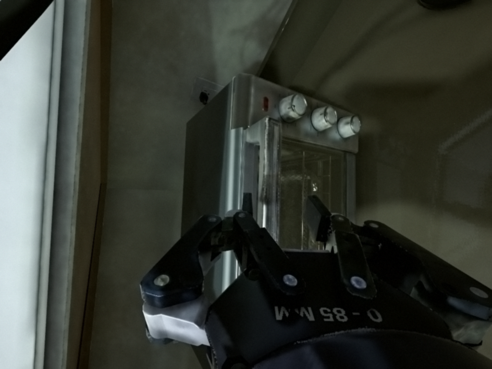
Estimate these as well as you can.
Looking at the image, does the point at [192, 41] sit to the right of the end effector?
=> no
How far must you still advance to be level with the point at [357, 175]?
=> approximately 221mm
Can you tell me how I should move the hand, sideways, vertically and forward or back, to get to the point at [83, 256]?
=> left by 328mm / down by 178mm / forward by 130mm
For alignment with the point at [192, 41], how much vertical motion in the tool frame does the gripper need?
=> up by 217mm
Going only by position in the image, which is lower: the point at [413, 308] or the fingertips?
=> the point at [413, 308]
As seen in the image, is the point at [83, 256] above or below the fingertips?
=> below
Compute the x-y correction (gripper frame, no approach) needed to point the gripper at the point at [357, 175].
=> right by 200mm / down by 50mm
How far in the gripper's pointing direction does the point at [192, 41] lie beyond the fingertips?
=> approximately 359mm
